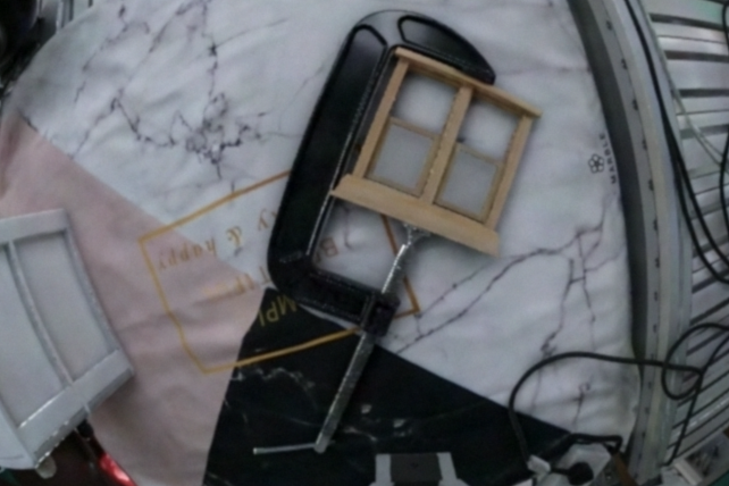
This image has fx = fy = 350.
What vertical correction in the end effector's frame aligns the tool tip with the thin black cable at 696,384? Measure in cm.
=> 8.0 centimeters down
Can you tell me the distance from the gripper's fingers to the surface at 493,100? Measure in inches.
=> 11.5 inches
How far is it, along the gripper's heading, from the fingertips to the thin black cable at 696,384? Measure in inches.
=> 4.6 inches
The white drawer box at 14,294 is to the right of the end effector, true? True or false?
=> false
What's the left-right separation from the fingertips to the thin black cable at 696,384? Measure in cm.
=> 33.8 centimeters to the right
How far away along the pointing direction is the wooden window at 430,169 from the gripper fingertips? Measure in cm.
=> 20.3 centimeters
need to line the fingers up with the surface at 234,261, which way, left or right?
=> left
